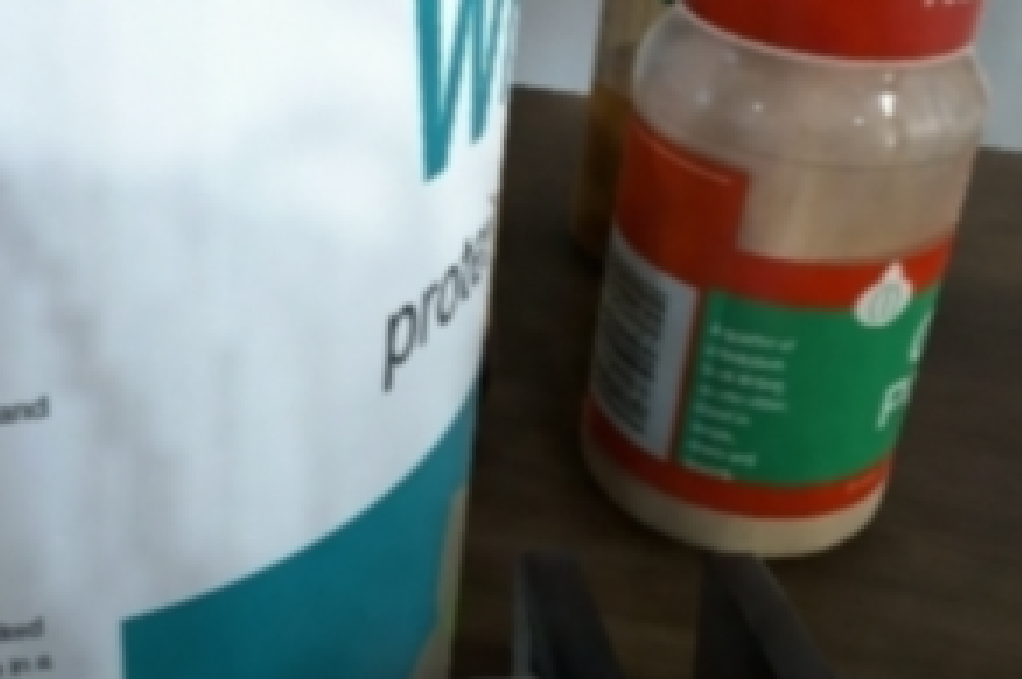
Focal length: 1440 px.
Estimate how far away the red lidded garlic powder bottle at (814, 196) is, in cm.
20.8
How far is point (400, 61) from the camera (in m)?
0.10
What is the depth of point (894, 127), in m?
0.20
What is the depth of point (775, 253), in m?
0.21
